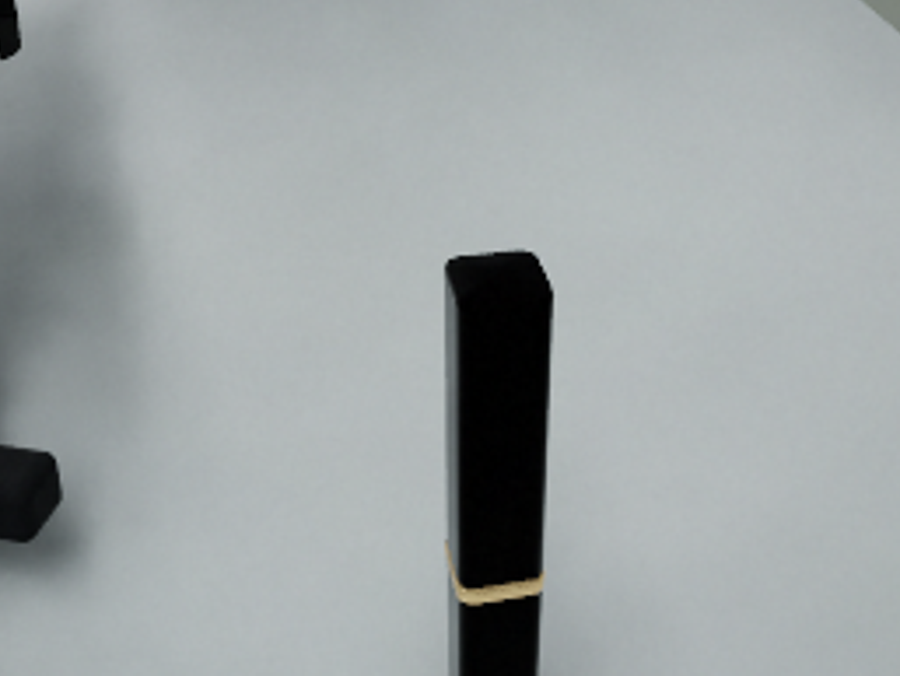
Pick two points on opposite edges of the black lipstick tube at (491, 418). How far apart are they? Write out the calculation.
True span ≈ 1.6 cm
Endpoints: (444, 418), (548, 418)
Span in pixels = 548 − 444 = 104 px
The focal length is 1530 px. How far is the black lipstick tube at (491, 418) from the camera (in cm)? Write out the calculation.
Distance = focal length × true span / span in pixels = 1530 × 1.6 / 104 = 23.5 cm
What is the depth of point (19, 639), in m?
0.29
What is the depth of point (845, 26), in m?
0.56
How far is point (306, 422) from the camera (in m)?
0.35
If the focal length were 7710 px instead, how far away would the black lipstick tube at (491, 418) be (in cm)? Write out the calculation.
Distance = focal length × true span / span in pixels = 7710 × 1.6 / 104 = 118.6 cm
